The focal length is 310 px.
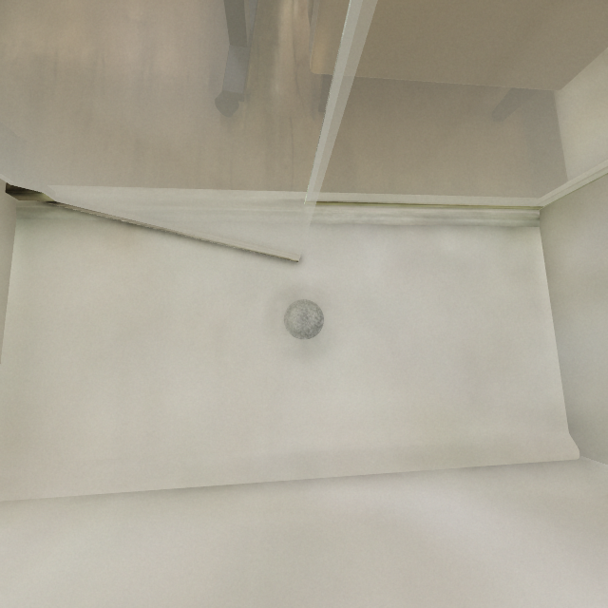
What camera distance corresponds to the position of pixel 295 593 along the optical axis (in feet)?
1.353

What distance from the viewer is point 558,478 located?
736mm

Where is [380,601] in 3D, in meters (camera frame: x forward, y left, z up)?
(0.395, -0.098, -0.383)

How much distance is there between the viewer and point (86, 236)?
836mm

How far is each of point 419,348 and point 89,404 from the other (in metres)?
0.892

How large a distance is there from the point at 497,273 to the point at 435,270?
20.0 centimetres

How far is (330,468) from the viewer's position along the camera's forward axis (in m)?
0.788

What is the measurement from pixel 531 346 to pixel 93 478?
4.067 feet

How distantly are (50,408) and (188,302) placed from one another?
1.374 ft

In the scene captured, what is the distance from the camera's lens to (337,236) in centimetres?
91.1

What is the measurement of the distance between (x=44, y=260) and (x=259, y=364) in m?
0.636

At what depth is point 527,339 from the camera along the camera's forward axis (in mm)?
925

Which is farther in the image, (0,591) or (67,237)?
(67,237)

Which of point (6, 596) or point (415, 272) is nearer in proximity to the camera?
point (6, 596)

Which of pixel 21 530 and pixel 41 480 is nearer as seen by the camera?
pixel 21 530

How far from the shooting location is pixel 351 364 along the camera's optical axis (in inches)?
33.85

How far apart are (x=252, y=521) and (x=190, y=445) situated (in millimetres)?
281

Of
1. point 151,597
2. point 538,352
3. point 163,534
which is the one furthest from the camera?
point 538,352

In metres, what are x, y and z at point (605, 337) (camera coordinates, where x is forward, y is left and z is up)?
(0.794, -0.781, -0.087)

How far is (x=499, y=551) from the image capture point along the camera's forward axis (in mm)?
484

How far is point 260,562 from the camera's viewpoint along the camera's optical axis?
47.3 centimetres

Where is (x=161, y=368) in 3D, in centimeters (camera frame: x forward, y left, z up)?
(80.7, 37.4, -16.9)

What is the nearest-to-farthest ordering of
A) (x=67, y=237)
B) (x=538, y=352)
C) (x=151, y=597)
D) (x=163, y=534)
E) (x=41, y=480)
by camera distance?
1. (x=151, y=597)
2. (x=163, y=534)
3. (x=41, y=480)
4. (x=67, y=237)
5. (x=538, y=352)
